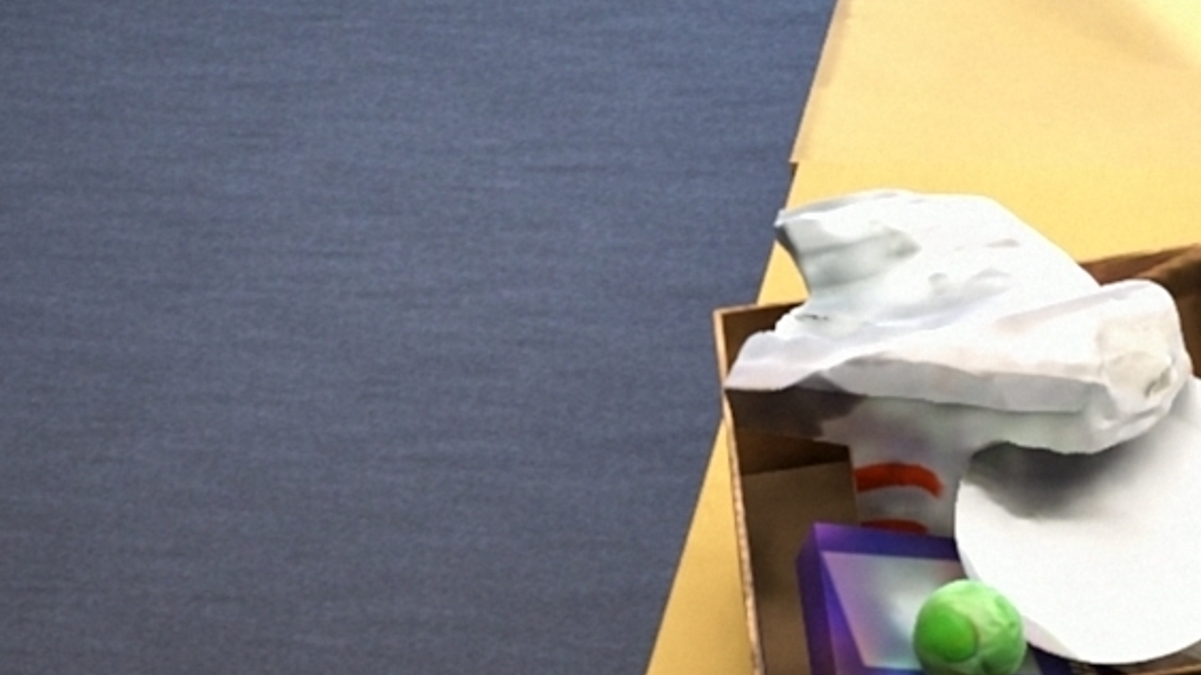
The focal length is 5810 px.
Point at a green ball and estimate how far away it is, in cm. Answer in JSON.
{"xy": [952, 629], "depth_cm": 397.3}
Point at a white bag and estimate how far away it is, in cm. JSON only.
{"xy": [884, 375], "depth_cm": 407.8}
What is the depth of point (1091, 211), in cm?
479.7
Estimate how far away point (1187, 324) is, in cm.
435.5
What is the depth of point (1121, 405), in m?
4.019
